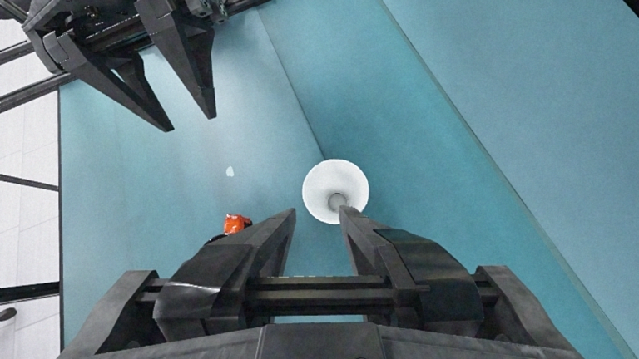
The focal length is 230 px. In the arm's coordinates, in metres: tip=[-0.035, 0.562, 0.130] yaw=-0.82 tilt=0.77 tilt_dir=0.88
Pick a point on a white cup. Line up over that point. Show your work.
White cup: pixel (335, 169)
Where the gripper would land: (331, 229)
Offset right in the image ≈ 0.010 m
Offset up in the image ≈ 0.075 m
Image right, in the arm's axes = (cos(yaw), sin(yaw)) = (cos(-0.82), sin(-0.82)) = (0.682, -0.731)
Image up, in the arm's axes = (-sin(yaw), cos(yaw)) = (0.731, 0.682)
Move = offset right * image right + offset up * image up = 0.010 * (0.682, -0.731) + 0.075 * (0.731, 0.682) = (0.062, 0.044) m
Target = tip + move = (-0.035, 0.562) + (0.062, 0.044) = (0.027, 0.606) m
Distance to move = sqrt(0.062^2 + 0.044^2) = 0.076 m
Lined up before the move (within 0.02 m)? 0.076 >= 0.02, so no
